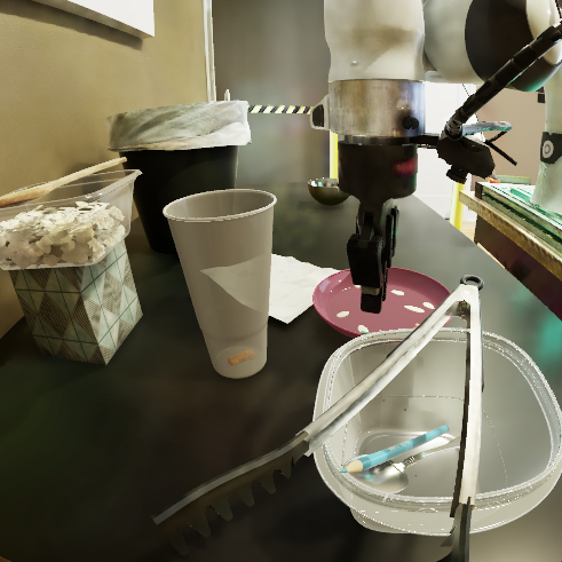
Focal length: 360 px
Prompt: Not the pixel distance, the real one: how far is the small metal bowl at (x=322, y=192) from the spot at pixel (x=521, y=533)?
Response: 811 mm.

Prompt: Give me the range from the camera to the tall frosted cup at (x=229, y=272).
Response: 286 mm.

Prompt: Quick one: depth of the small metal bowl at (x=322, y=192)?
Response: 873 mm.

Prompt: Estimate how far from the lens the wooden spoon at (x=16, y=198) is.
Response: 234 mm.

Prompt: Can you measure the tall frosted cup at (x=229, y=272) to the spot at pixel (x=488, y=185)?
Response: 717 mm.

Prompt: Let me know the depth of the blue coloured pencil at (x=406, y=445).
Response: 202 mm.

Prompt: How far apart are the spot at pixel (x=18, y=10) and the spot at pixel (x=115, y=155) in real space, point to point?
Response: 448 mm.

